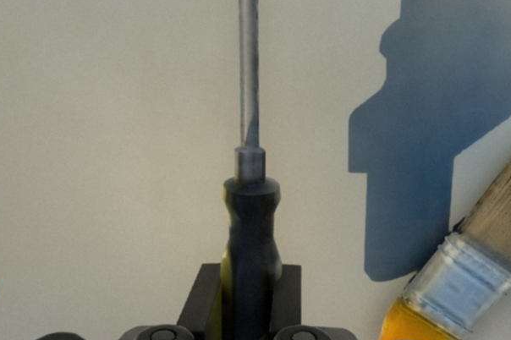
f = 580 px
Q: how much sideways and how much vertical for the gripper to target the paint brush
(Unit: metres) Use signs: + is right and up.
A: (+0.079, +0.011)
Q: What forward distance along the approach axis separates the fingertips from the paint brush in metres?
A: 0.038
